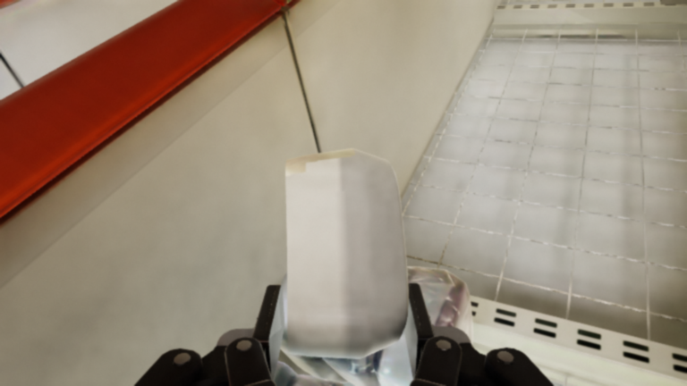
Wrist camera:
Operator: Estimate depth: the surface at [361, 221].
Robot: Its depth is about 16 cm.
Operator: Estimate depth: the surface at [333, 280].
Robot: Its depth is about 16 cm.
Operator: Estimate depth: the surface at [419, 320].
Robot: Its depth is about 16 cm.
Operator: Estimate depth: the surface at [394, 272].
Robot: Its depth is about 16 cm.
